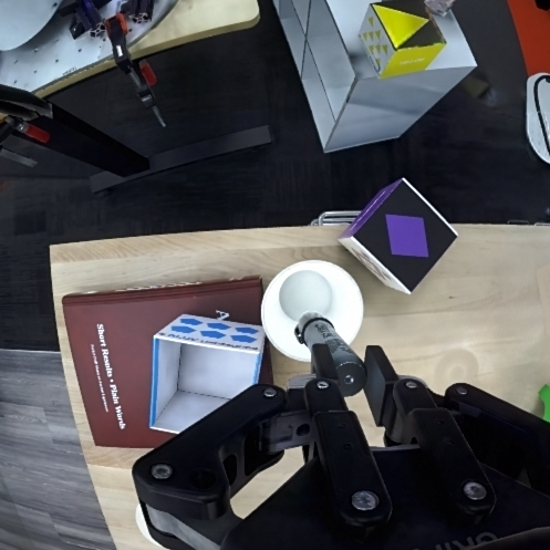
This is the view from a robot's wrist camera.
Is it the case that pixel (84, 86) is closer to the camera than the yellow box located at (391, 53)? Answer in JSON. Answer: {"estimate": false}
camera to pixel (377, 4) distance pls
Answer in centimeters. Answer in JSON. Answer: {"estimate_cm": 52}
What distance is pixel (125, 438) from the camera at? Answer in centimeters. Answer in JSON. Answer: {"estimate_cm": 40}
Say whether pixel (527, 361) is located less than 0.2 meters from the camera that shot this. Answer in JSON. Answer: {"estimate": false}
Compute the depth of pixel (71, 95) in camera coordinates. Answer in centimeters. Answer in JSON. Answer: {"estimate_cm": 125}
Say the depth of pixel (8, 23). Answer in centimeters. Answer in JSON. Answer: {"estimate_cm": 31}
